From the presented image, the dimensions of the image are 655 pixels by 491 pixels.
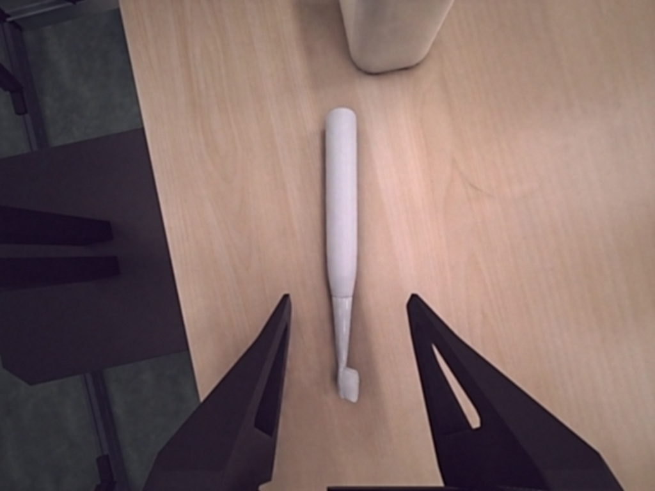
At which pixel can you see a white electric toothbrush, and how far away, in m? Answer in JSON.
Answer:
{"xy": [341, 286], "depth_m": 0.160}

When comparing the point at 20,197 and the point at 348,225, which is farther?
the point at 20,197

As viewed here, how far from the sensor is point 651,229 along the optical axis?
0.603 ft

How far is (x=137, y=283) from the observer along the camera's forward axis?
548mm

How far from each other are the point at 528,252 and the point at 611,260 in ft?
0.241

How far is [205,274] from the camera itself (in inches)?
7.13

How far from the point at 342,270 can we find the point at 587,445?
0.403ft

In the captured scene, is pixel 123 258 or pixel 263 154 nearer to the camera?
pixel 263 154

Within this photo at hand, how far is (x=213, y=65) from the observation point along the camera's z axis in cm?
18.7

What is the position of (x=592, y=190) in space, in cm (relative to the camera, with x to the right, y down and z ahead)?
(23.4, -4.8, 18.5)

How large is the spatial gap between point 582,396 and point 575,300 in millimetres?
81

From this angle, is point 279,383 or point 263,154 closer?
point 279,383

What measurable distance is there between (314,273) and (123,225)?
2.133ft

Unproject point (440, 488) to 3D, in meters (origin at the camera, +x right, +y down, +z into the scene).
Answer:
(0.043, 0.093, 0.080)

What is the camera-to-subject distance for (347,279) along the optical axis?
15.9cm

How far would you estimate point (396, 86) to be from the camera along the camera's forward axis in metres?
0.187

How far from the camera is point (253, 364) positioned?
7.7 centimetres

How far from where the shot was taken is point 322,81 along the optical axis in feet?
0.613
